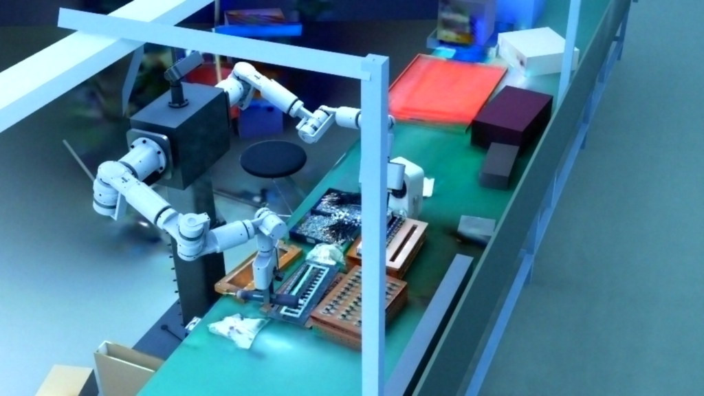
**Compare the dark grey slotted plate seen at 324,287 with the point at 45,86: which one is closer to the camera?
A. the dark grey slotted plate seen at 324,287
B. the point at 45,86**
B

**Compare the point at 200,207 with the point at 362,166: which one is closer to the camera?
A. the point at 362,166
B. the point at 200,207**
A

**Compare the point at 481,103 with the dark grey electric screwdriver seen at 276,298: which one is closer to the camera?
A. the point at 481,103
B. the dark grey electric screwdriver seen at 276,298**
B

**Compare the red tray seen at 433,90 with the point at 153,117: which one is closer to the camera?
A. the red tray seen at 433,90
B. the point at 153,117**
B

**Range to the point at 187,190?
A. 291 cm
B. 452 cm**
A

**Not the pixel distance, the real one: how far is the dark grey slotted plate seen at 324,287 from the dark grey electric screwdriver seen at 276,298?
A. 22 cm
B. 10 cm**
A

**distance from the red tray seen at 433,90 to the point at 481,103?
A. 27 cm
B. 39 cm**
A

